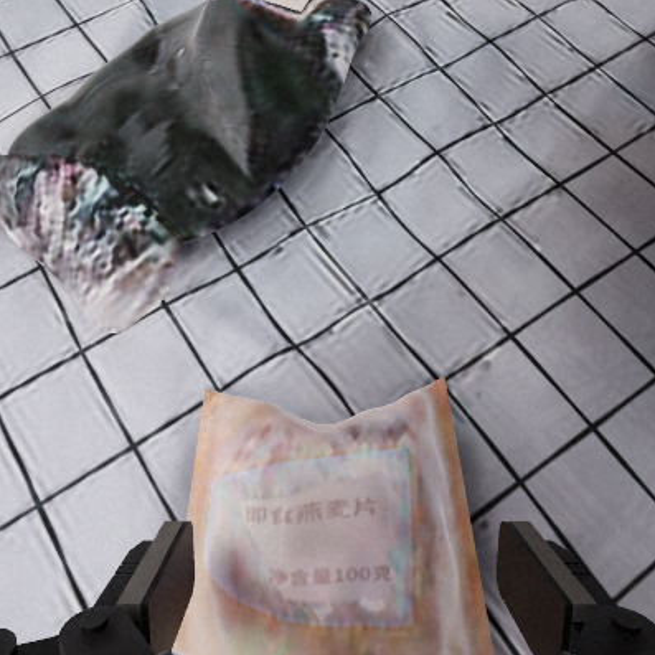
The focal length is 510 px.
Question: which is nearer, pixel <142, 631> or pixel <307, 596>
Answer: pixel <142, 631>

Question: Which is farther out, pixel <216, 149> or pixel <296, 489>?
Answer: pixel <216, 149>

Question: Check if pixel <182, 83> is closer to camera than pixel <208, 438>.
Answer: no

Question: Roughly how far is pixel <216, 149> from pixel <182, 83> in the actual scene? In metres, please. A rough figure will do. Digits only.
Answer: 0.05

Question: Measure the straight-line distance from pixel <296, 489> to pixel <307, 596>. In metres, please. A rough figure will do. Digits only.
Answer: 0.03

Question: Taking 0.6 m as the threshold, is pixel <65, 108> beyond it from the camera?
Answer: no

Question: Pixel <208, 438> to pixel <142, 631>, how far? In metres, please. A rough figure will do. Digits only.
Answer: 0.08

